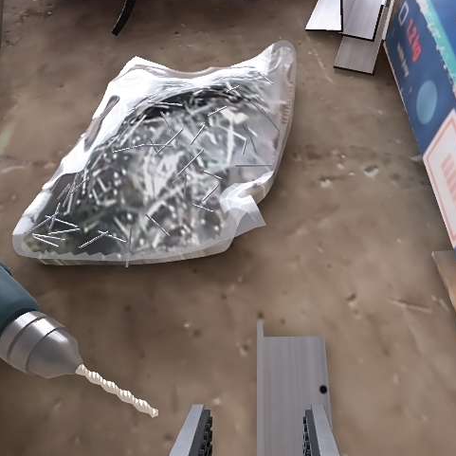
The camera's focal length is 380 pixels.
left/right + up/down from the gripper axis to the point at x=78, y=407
left: 3.4 inches and down: 0.7 inches
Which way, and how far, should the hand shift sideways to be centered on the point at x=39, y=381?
left: 4.3 inches
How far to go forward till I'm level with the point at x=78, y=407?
1.9 inches
